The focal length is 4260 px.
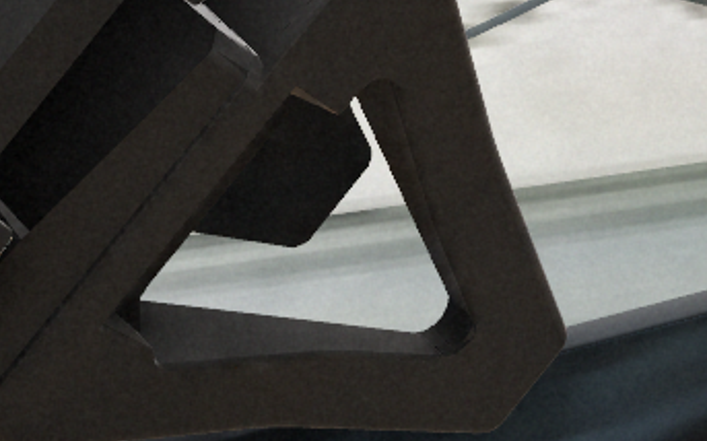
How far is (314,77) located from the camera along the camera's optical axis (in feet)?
1.333

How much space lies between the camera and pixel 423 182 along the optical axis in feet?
1.425

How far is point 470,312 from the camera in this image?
1.486ft

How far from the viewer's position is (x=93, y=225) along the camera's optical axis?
40.2 cm

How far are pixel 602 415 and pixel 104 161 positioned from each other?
0.120 metres

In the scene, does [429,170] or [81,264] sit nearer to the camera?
[81,264]

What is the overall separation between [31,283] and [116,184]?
12mm

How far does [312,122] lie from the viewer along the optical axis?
1.618 feet

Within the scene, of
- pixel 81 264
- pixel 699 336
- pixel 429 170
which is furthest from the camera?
pixel 699 336

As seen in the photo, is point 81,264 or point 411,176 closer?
point 81,264

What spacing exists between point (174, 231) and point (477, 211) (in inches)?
1.89

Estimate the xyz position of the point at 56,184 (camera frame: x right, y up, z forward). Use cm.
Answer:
(-2.8, 0.3, 40.5)

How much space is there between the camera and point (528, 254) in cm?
45.3

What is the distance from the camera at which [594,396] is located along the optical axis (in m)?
0.501

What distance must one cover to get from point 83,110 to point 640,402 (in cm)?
11.9

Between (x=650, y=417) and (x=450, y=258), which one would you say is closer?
(x=450, y=258)

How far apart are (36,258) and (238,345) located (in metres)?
0.039

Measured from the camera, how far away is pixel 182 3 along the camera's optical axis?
0.405 metres

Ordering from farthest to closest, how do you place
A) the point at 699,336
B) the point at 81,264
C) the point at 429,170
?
the point at 699,336 > the point at 429,170 > the point at 81,264

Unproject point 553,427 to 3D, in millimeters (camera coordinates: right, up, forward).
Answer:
(23, -24, 500)

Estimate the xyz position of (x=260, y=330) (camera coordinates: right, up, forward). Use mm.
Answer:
(-10, -11, 440)

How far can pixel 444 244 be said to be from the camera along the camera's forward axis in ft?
1.457

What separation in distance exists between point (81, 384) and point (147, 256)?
15 millimetres
